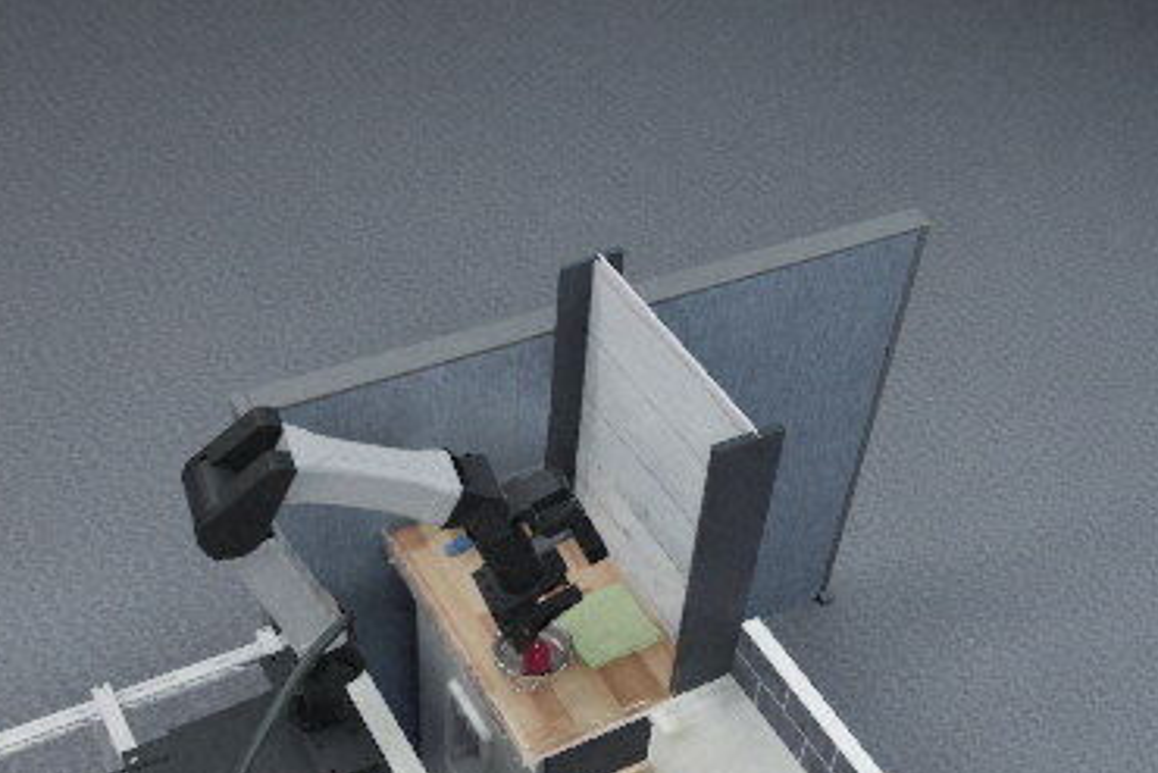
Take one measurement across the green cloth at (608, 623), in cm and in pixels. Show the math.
Real span ≈ 9.8 cm
Endpoints: (573, 639), (641, 610)
Apparent span = √((641 - 573)² + (639 - 610)²) = 74 px
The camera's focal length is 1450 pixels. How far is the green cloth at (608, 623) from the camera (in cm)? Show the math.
Depth = focal length · real span / apparent span = 1450 · 9.8 / 74 = 192.0 cm
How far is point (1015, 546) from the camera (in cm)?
290.1
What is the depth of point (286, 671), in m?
1.703
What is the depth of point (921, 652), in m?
2.679
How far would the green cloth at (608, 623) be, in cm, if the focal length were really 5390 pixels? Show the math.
Depth = focal length · real span / apparent span = 5390 · 9.8 / 74 = 713.8 cm
